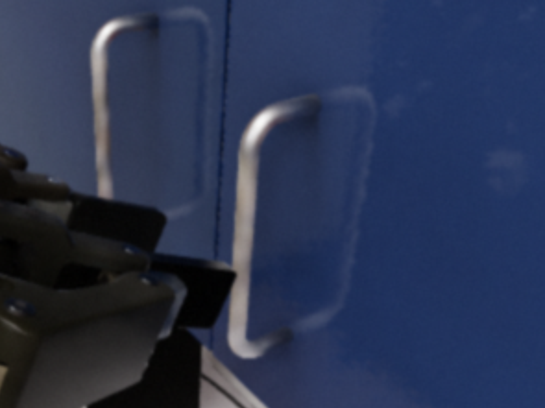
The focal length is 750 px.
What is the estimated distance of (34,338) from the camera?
0.459 feet

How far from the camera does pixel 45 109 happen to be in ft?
1.514

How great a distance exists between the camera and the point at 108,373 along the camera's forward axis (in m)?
0.174

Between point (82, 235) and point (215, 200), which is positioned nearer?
point (82, 235)

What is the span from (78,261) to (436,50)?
11.4cm

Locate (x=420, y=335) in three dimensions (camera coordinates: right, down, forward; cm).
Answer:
(4.9, 4.4, 25.0)

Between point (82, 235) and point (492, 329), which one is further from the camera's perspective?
point (492, 329)

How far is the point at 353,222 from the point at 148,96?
5.47 inches

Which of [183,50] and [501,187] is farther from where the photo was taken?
[183,50]

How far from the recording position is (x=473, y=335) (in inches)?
9.10

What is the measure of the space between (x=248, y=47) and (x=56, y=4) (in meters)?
0.171

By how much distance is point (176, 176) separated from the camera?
1.164 feet

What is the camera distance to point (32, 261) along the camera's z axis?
18.7 cm

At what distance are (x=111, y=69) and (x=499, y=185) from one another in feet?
0.750

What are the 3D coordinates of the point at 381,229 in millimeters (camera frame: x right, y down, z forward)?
(36, 9, 252)

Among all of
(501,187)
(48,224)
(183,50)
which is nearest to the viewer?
(48,224)

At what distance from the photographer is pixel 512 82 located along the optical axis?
0.199m

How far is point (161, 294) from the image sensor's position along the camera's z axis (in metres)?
0.184

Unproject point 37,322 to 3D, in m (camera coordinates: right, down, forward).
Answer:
(-0.045, 0.023, 0.143)

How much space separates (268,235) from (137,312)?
0.137 meters

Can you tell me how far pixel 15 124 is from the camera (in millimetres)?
510

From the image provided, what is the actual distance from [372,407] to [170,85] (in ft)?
0.534

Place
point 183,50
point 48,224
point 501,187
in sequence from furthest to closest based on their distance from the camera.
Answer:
point 183,50
point 501,187
point 48,224
